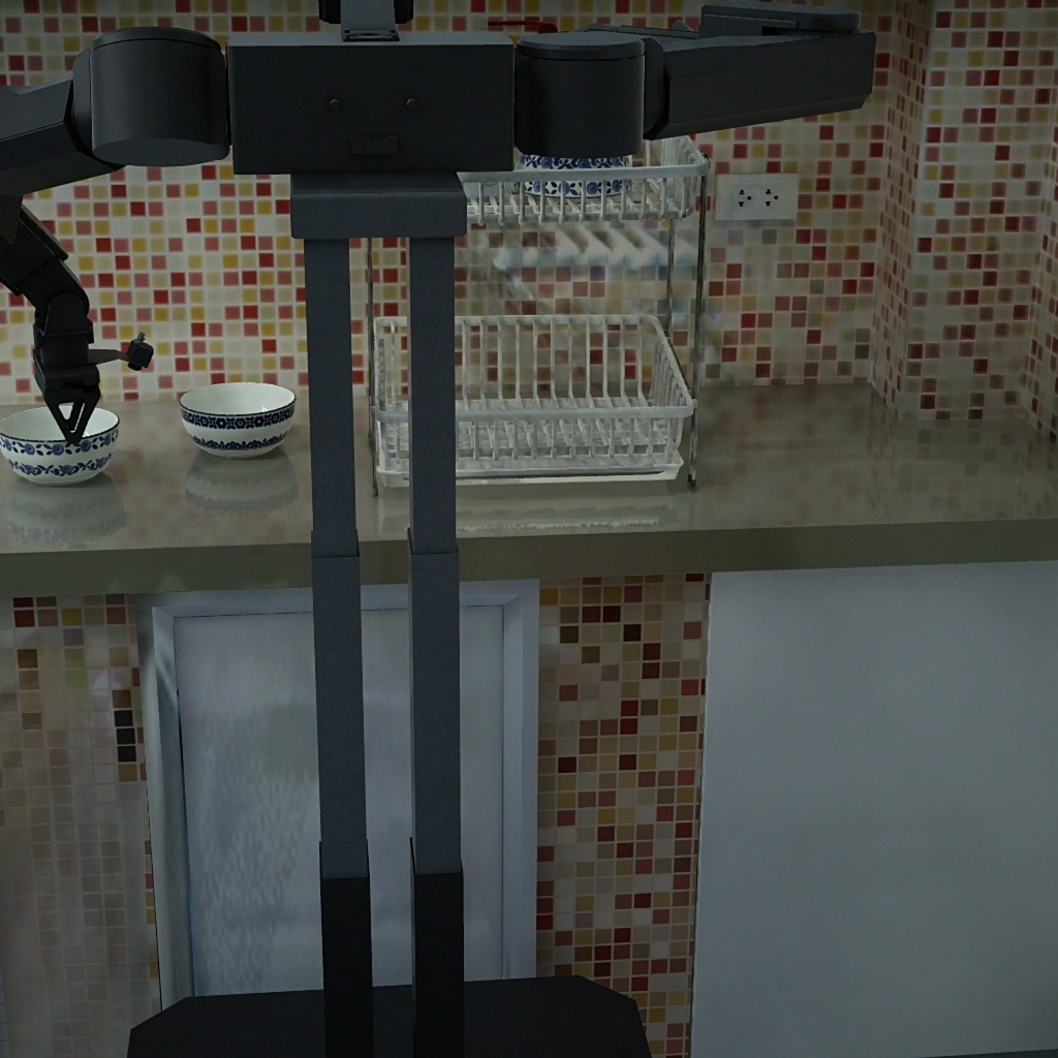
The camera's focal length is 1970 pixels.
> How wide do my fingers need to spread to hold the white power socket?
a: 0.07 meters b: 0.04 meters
a
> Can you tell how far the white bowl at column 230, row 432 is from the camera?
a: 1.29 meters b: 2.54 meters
b
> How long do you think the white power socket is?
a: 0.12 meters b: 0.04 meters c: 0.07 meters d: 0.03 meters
a
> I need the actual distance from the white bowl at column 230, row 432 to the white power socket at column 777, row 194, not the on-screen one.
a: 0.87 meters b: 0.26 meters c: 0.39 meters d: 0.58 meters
a
